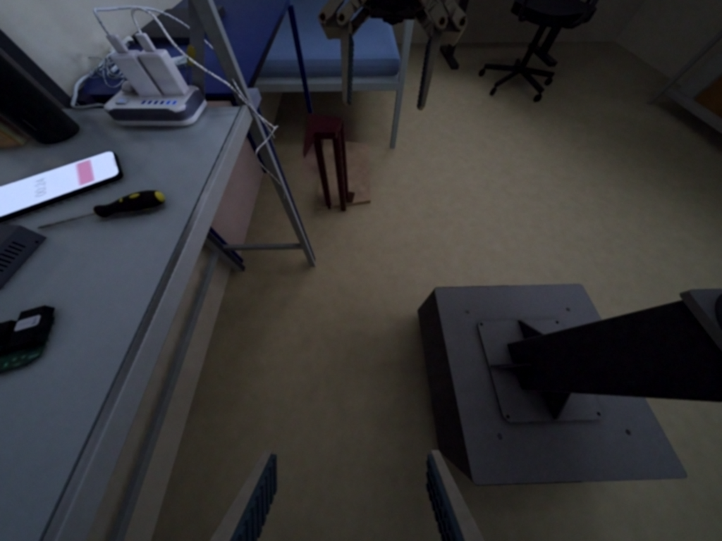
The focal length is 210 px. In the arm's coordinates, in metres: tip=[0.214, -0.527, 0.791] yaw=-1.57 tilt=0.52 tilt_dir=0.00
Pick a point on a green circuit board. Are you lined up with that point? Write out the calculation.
Green circuit board: pixel (35, 331)
Where the gripper would land: (359, 390)
Error right in the picture ≈ -0.316 m
Error up in the picture ≈ 0.078 m
Picture right, in the arm's axes = (cos(yaw), sin(yaw)) = (cos(-1.57), sin(-1.57)) = (0.001, -1.000)
Picture up, in the arm's axes = (-sin(yaw), cos(yaw)) = (1.000, 0.001)
Move = error right · picture right + error up · picture up = -0.316 · (0.001, -1.000) + 0.078 · (1.000, 0.001) = (0.078, 0.316) m
Target = tip + move = (0.214, -0.527) + (0.078, 0.316) = (0.292, -0.211) m
Length of the move = √(0.078² + 0.316²) = 0.325 m
Lined up (within 0.02 m)? 0.325 ≥ 0.02, so no
